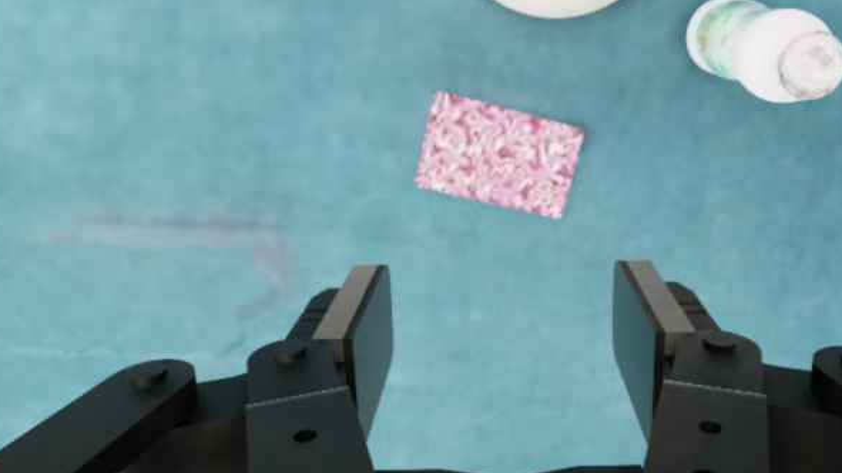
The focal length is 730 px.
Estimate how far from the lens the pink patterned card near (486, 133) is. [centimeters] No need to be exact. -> 40
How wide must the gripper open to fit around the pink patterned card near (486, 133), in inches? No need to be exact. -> 2
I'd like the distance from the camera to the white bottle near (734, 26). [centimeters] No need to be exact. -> 33
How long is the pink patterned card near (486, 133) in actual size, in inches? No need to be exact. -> 3
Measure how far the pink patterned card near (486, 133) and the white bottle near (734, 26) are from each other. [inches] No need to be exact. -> 6
